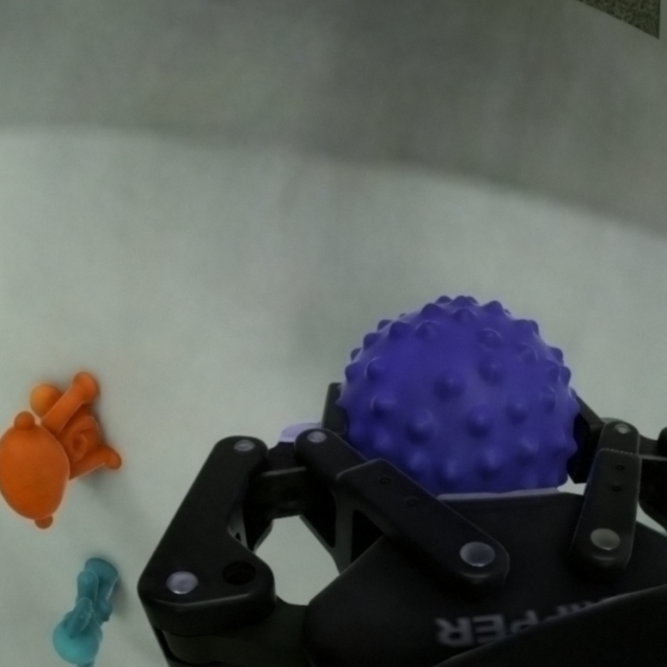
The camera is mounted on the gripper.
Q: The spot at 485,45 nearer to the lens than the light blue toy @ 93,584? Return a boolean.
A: True
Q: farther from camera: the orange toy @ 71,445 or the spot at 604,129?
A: The orange toy @ 71,445
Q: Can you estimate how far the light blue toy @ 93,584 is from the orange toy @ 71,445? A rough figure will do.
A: 12 cm
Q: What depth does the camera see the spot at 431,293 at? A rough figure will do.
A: 22 cm
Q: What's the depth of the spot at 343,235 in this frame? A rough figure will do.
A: 21 cm
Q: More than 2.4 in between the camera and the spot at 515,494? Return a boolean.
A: True
